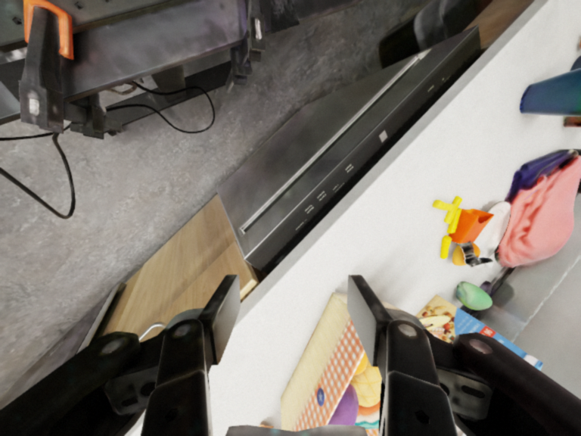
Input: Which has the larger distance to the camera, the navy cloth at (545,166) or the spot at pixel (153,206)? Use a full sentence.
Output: From the camera's viewpoint, the farther of the navy cloth at (545,166) and the spot at pixel (153,206) is the spot at pixel (153,206).
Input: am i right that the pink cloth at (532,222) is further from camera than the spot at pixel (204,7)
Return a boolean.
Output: true
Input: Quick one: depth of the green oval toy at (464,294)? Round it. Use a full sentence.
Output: The depth of the green oval toy at (464,294) is 0.49 m.
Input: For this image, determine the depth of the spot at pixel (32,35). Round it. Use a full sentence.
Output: The spot at pixel (32,35) appears at a camera distance of 0.17 m.
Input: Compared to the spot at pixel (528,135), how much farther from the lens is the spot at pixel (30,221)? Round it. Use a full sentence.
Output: Along the optical axis, the spot at pixel (30,221) is offset behind the spot at pixel (528,135) by 0.35 m.
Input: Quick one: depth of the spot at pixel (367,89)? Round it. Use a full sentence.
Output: The distance from the camera to the spot at pixel (367,89) is 0.52 m.
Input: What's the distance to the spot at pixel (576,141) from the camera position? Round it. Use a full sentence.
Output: From where the picture was taken, the spot at pixel (576,141) is about 0.56 m away.
